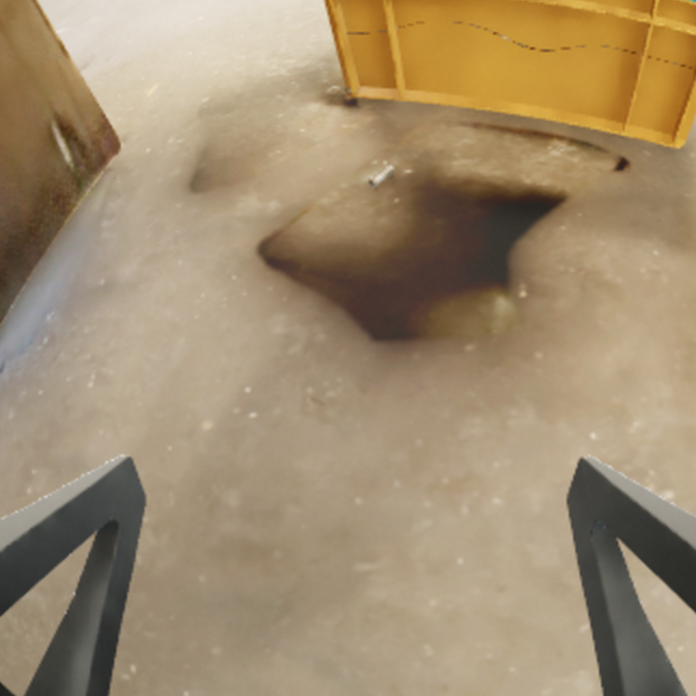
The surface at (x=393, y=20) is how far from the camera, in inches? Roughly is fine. 17
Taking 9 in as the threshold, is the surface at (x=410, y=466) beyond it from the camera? Yep
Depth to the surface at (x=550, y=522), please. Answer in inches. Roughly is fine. 13
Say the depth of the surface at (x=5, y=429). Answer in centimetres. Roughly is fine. 44
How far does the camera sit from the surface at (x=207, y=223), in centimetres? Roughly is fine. 50
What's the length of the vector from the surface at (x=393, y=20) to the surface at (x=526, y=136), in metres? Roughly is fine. 0.18
